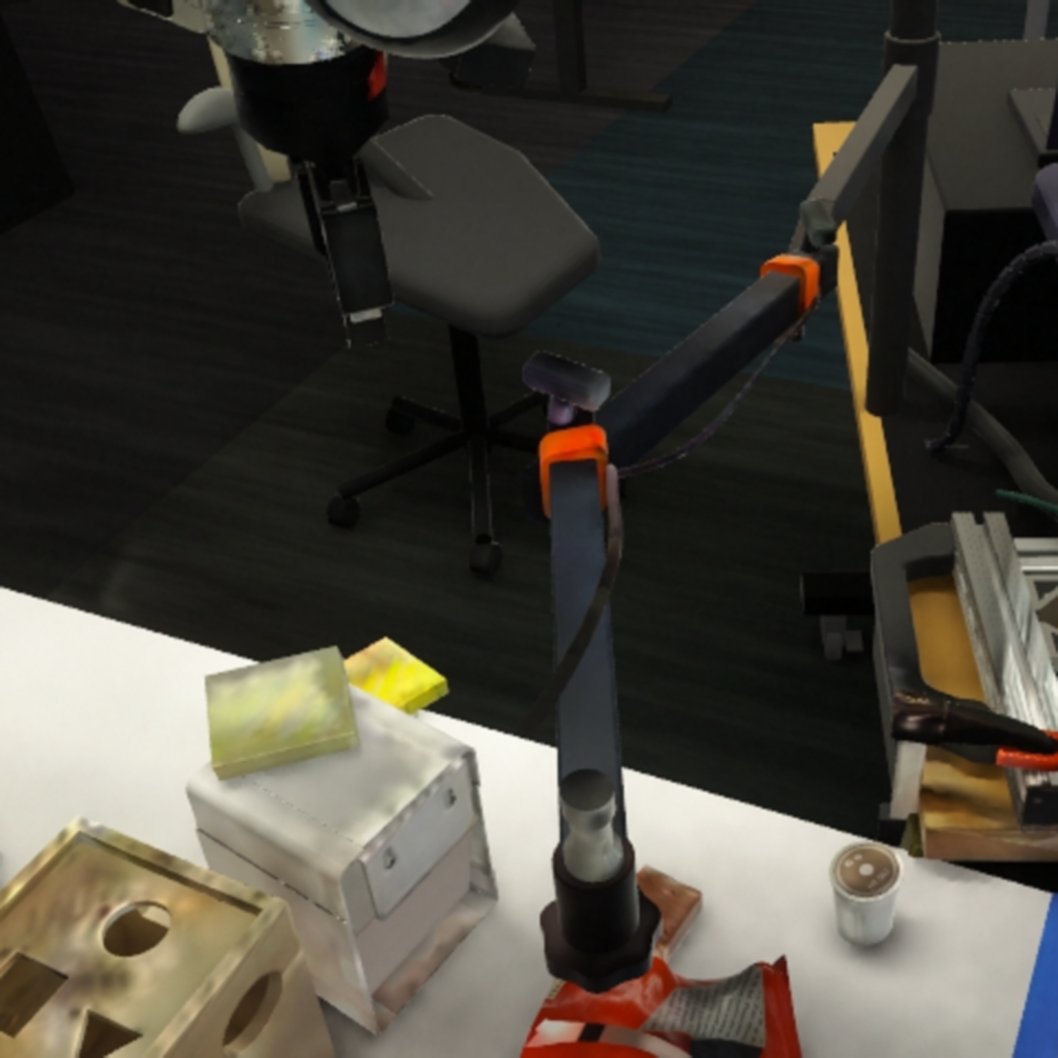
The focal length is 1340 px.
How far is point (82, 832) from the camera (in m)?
0.722
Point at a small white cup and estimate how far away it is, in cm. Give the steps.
Position in the image: (871, 891)
Opposite edges: (866, 840), (866, 945)
Span in the image = 945 - 840 = 105 px
Real span ≈ 6.2 cm
Distance = focal length × real span / span in the image = 1340 × 6.2 / 105 = 79.1 cm
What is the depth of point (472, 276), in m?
2.012
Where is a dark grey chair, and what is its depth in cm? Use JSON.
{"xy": [503, 267], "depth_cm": 203.2}
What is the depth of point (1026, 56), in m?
1.481
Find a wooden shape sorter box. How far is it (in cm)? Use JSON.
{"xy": [241, 1006], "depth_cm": 76.0}
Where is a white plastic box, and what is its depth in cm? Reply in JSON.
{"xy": [329, 818], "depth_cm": 72.3}
